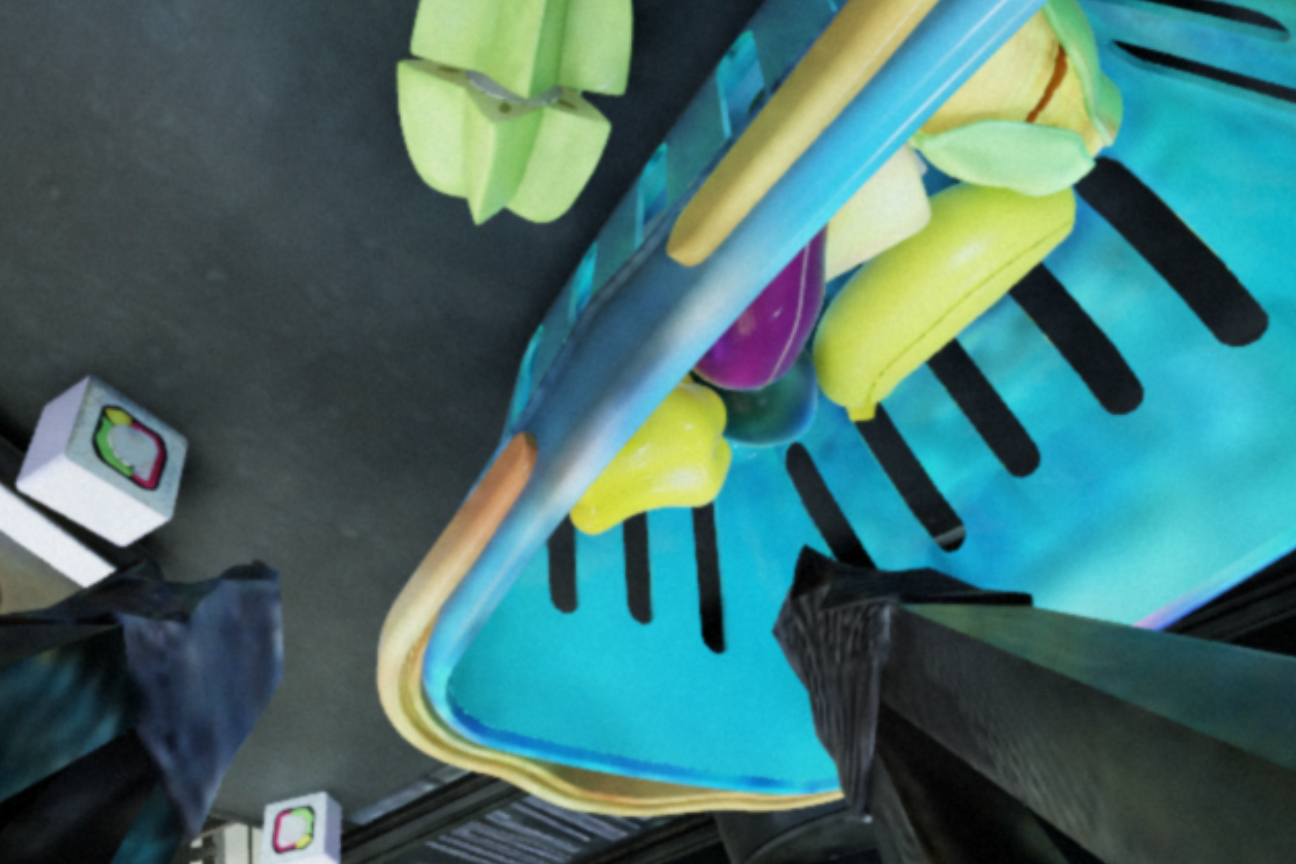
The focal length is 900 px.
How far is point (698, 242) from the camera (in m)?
0.139
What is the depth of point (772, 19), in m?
0.204
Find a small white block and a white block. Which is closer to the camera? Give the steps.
Small white block: pixel (294, 840), depth ≈ 50.1 cm
White block: pixel (89, 469), depth ≈ 26.3 cm
Compare the depths: 26.3 < 50.1
Closer: white block
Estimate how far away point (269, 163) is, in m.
0.240
